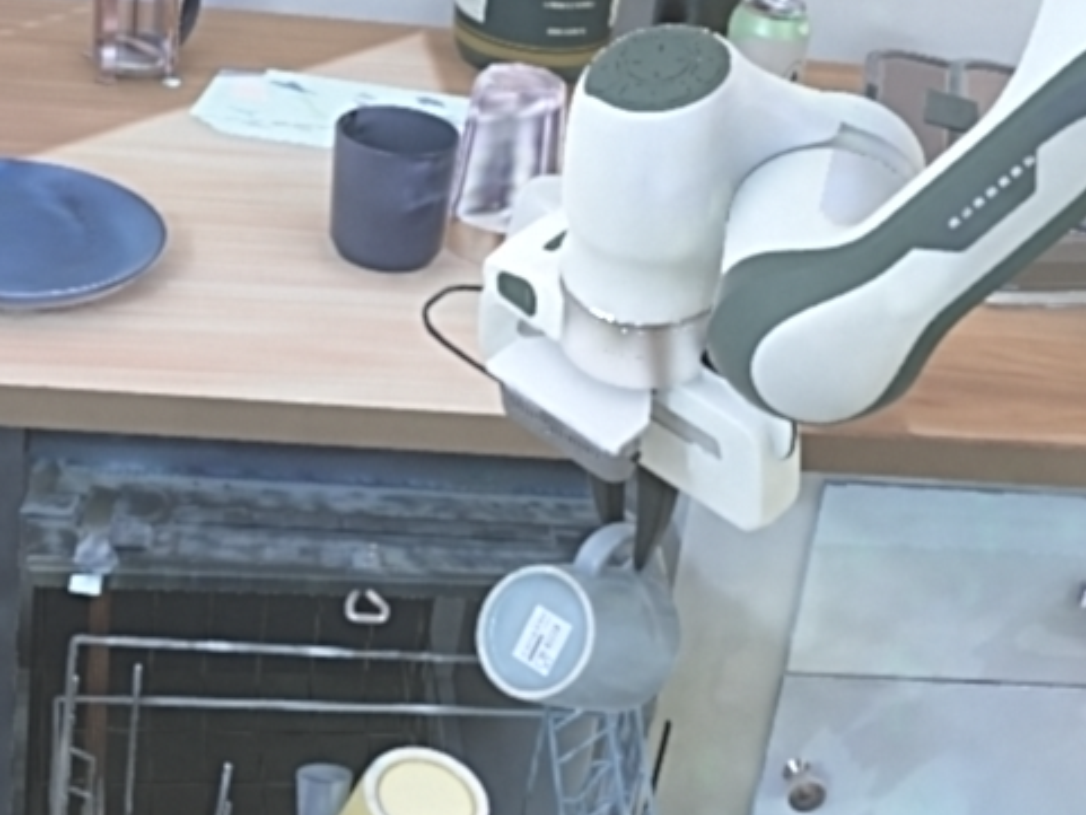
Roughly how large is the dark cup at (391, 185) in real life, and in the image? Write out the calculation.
Physical size ≈ 12.1 cm
Opposite edges: (382, 273), (401, 106)
Size in pixels = √((401 − 382)² + (273 − 106)²) = 168 px
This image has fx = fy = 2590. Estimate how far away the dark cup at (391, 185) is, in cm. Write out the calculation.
Distance from the camera = focal length × physical size / size in pixels = 2590 × 12.1 / 168 = 186.5 cm
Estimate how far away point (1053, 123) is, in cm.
111.6
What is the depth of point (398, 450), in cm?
168.8
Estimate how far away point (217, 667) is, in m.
2.37
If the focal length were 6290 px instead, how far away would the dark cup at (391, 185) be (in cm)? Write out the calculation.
Distance from the camera = focal length × physical size / size in pixels = 6290 × 12.1 / 168 = 453.0 cm
